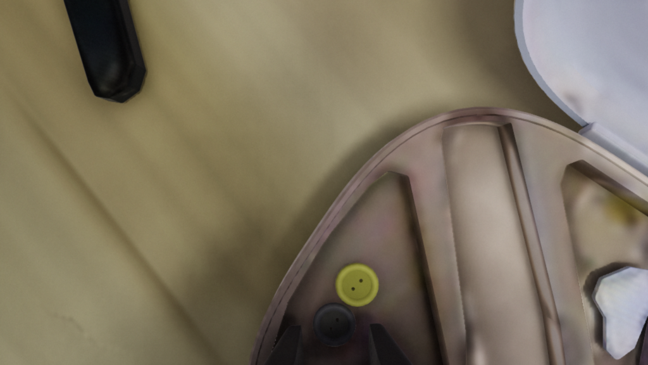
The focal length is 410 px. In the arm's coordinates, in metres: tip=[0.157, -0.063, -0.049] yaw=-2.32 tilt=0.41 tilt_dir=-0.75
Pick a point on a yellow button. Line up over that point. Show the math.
Yellow button: at (366, 286)
Where the gripper would land: (335, 337)
Gap right in the image ≈ 0.008 m
Gap up in the image ≈ 0.013 m
Image right, in the arm's axes = (cos(yaw), sin(yaw)) = (cos(-2.32), sin(-2.32)) = (-0.681, -0.732)
Image up, in the arm's axes = (-sin(yaw), cos(yaw)) = (0.732, -0.681)
Move = gap right * image right + gap up * image up = 0.008 * (-0.681, -0.732) + 0.013 * (0.732, -0.681) = (0.004, -0.015) m
Target = tip + move = (0.157, -0.063) + (0.004, -0.015) = (0.161, -0.078) m
Length of the move = sqrt(0.004^2 + (-0.015)^2) = 0.016 m
Already lined up (within 0.02 m)? 0.016 < 0.02, so yes
